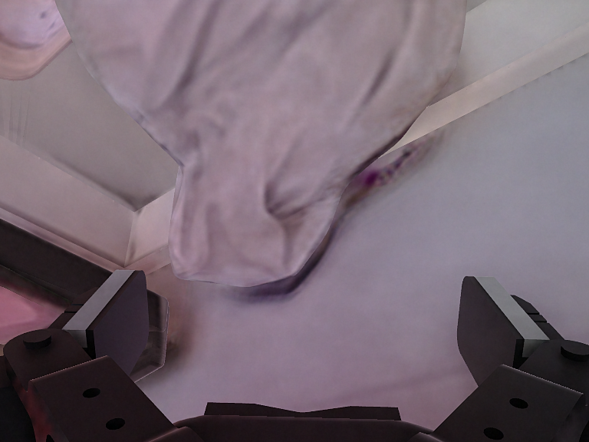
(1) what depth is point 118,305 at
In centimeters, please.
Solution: Approx. 12.5 centimeters
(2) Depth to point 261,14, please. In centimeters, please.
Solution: Approx. 16.6 centimeters
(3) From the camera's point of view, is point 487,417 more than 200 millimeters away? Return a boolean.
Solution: False
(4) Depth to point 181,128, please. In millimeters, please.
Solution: Approx. 208 millimeters
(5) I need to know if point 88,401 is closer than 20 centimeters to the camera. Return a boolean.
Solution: True
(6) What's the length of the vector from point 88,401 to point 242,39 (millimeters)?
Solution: Approx. 130 millimeters
